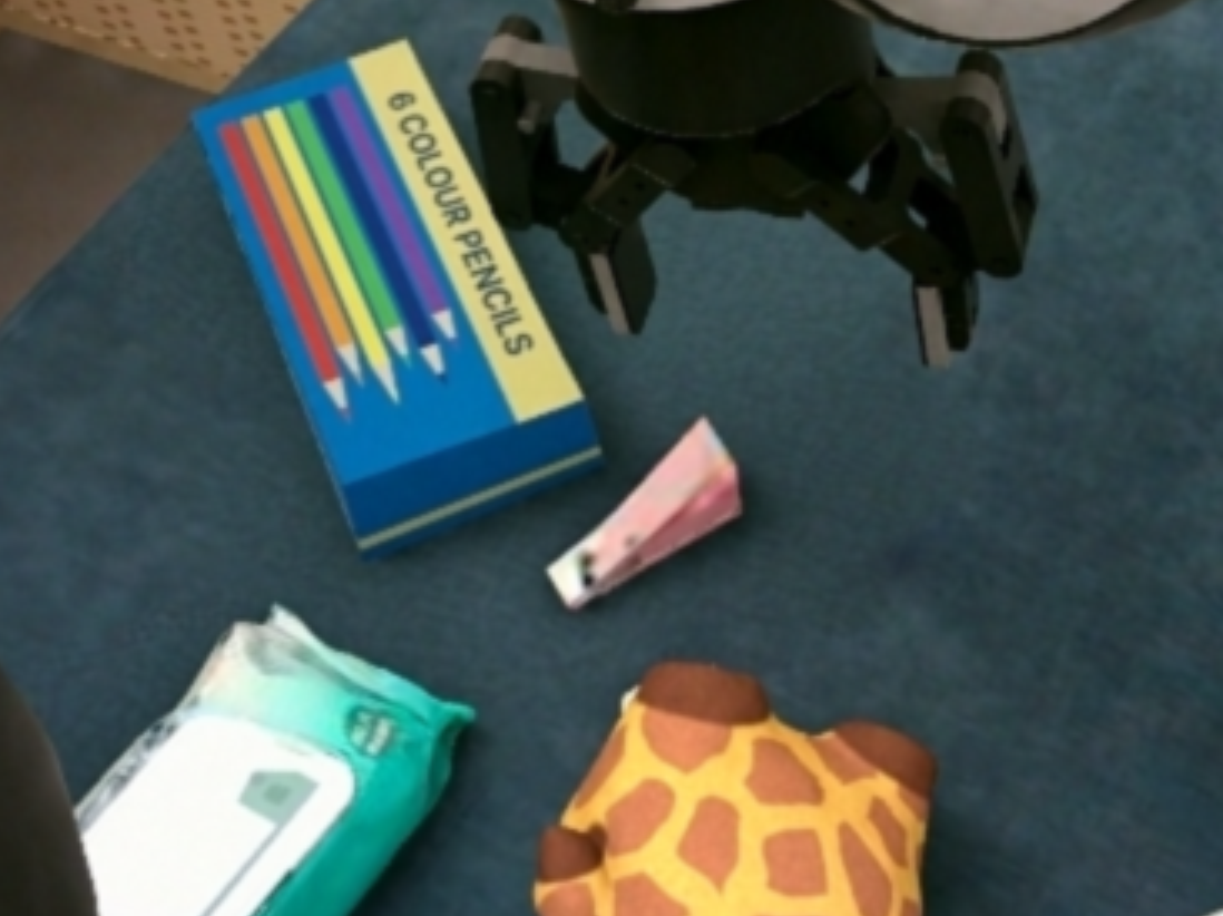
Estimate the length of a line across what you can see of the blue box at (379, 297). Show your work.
Real size ≈ 9.7 cm
Edges: (277, 337), (508, 247)
Size in pixels = √((508 − 277)² + (337 − 247)²) = 248 px
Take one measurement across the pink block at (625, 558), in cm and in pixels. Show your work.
Real size ≈ 8.6 cm
Edges: (569, 614), (731, 457)
Size in pixels = √((731 − 569)² + (614 − 457)²) = 226 px
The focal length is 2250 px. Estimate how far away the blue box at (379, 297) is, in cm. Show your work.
Distance = focal length × real size / size in pixels = 2250 × 9.7 / 248 = 88.0 cm
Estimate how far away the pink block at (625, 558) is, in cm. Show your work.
Distance = focal length × real size / size in pixels = 2250 × 8.6 / 226 = 85.6 cm
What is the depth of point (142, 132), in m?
2.008
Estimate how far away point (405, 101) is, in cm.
95.6
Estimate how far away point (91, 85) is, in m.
2.043
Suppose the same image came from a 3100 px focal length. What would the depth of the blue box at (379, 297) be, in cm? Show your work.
Distance = focal length × real size / size in pixels = 3100 × 9.7 / 248 = 121.2 cm
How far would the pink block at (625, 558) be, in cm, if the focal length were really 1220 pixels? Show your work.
Distance = focal length × real size / size in pixels = 1220 × 8.6 / 226 = 46.4 cm
